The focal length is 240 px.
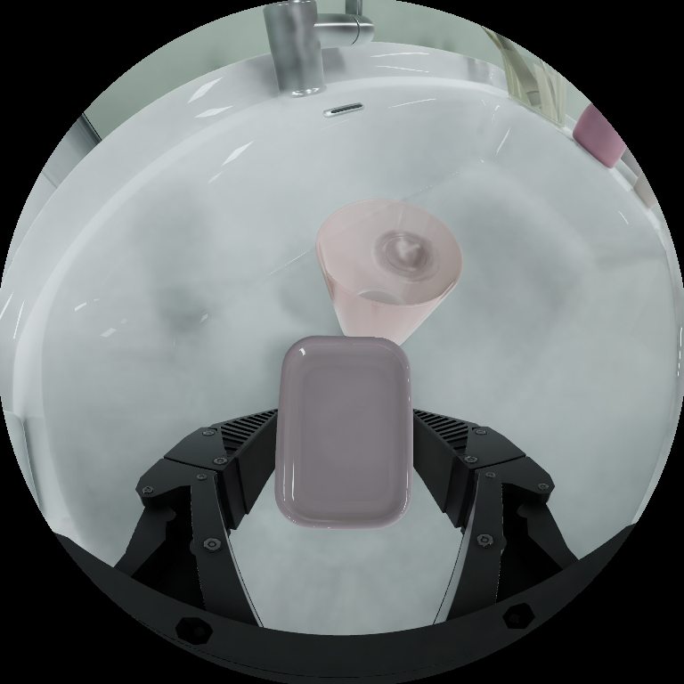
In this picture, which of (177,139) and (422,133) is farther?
(422,133)

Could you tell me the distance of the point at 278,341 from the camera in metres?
0.199

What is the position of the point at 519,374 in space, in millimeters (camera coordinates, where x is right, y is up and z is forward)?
(157, -29, 169)

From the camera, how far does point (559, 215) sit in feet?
0.685

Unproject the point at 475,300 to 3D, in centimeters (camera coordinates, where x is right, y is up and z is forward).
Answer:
(12.8, 4.0, 20.3)

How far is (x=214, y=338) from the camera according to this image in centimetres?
19.9

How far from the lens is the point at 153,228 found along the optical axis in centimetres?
11.9

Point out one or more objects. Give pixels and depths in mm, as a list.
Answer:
- pink cup (383, 270): 187 mm
- chrome tap (293, 76): 109 mm
- mauve soap container (359, 454): 101 mm

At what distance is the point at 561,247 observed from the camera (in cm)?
21.1

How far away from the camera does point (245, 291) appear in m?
0.213

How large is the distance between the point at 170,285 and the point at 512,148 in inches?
18.55

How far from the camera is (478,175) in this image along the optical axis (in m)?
0.253

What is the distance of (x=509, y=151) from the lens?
214 mm

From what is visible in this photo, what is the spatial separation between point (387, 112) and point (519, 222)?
217 mm

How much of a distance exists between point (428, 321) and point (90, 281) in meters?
0.286

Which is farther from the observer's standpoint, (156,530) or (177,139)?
(177,139)

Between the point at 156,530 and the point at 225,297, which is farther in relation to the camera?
the point at 225,297

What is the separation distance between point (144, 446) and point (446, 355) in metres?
0.241
